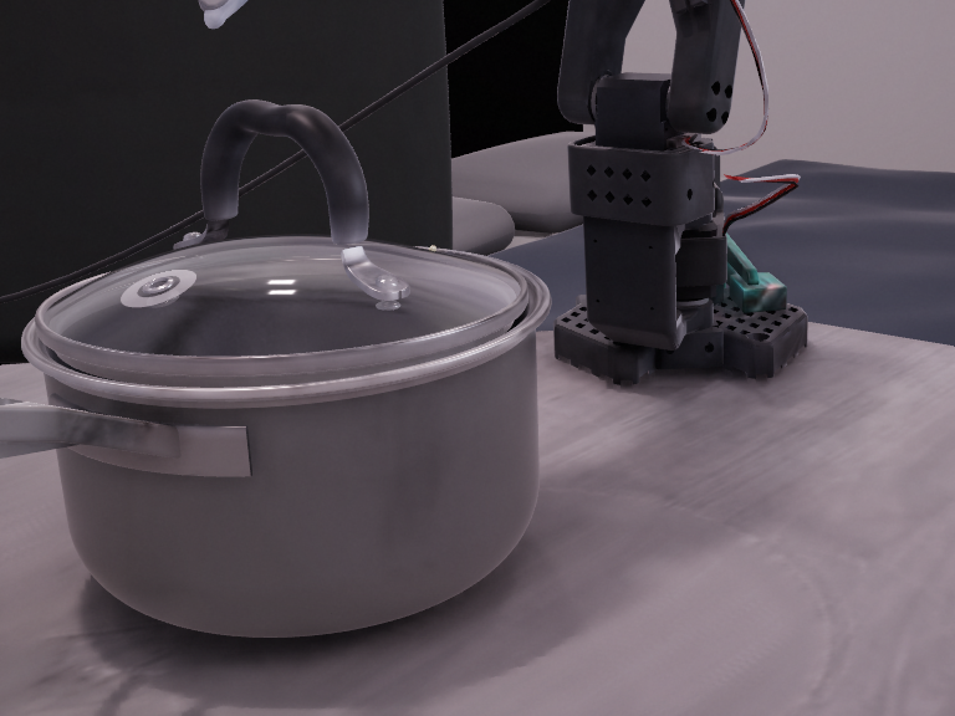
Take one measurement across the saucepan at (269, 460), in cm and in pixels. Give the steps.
True size ≈ 13.7 cm
Edge pixels: (63, 494), (538, 418)
Size in pixels = sqrt((538 - 63)^2 + (494 - 418)^2) = 481 px
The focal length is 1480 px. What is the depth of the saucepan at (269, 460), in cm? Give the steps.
Distance from the camera = focal length * true size / size in pixels = 1480 * 13.7 / 481 = 42.2 cm
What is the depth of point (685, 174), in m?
0.565
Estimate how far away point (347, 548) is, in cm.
39.5
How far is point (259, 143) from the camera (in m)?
1.196
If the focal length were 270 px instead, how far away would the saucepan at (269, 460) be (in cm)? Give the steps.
Distance from the camera = focal length * true size / size in pixels = 270 * 13.7 / 481 = 7.7 cm
